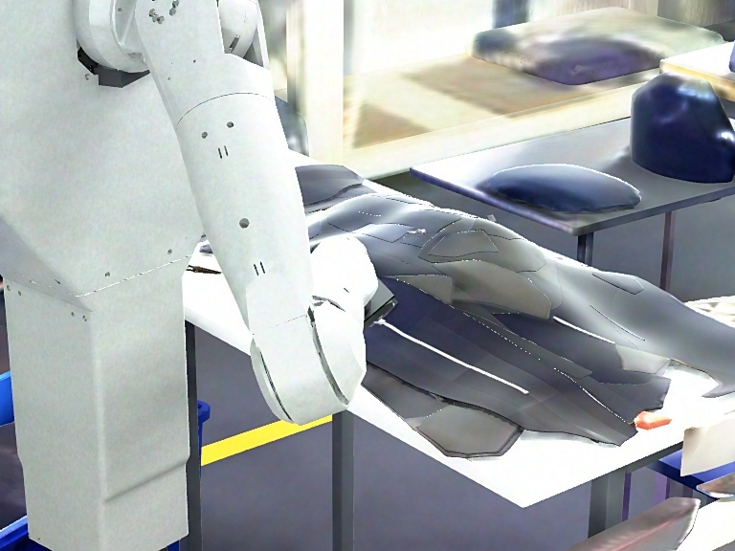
Between the dark garment near (446, 365) and the dark blue oval cloth near (608, 193), what's the distance?
a: 317 centimetres
b: 158 centimetres
Answer:
b
From the viewpoint of this shot, is the dark garment near (446, 365) under 300 centimetres away?
a: Yes
b: No
Answer:
a
I want to know how far the dark blue oval cloth near (608, 193) is from the camera.
a: 387 centimetres
b: 176 centimetres
Answer:
a
